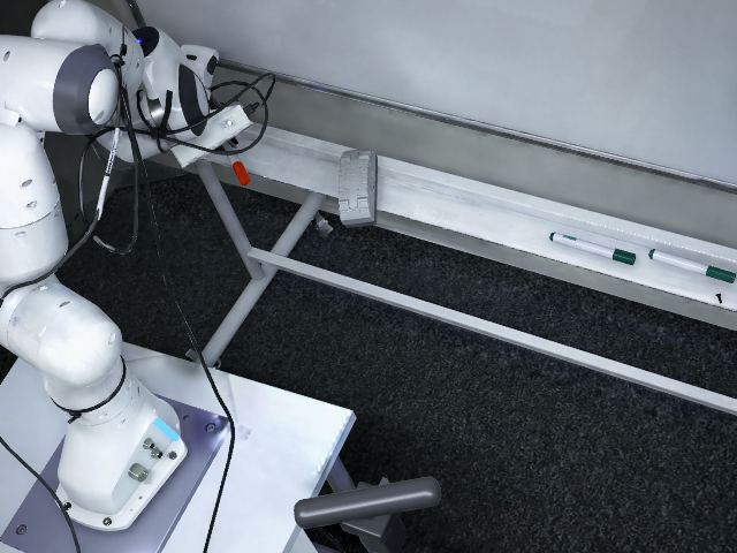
Query: Please tell me the depth of the eraser near [356, 198] as seen from the camera. (in m) No need to be exact.
Result: approximately 2.2 m
Query: the camera and pixel [612, 455] more than 4 m apart?
Result: no
Query: Would you say the marker near [608, 251] lies more than 4.1 m from where the camera is?
Result: no
Query: Give me the depth of pixel [675, 92]. (in m) No need to be exact.
Result: approximately 1.7 m
Query: What's the spatial distance between the marker near [608, 251] and the eraser near [356, 198]? (in m) No need to be exact.
Result: approximately 0.4 m
Query: Say whether pixel [399, 388] is located less than 2 m from the camera that shot this.
Result: no
